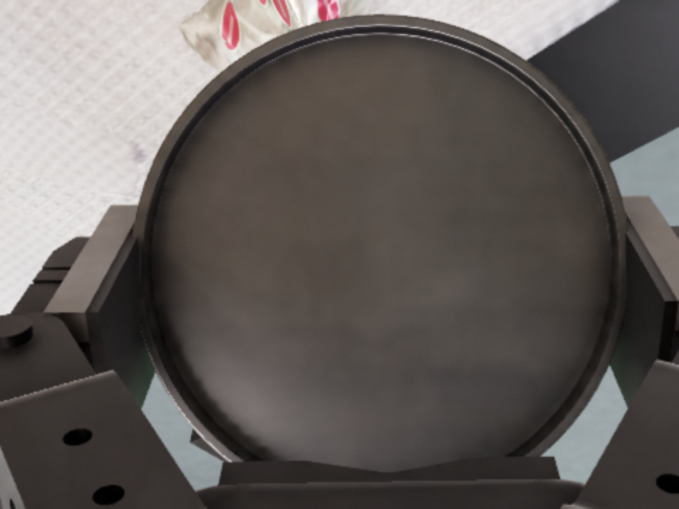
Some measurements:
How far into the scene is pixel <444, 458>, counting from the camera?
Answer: around 14.0 centimeters
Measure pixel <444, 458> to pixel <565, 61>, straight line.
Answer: around 109.0 centimeters
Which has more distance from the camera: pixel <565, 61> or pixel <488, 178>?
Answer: pixel <565, 61>
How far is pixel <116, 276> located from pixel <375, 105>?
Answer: around 4.3 centimeters
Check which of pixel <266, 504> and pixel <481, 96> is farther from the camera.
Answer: pixel <481, 96>
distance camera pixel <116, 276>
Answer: around 12.8 centimeters
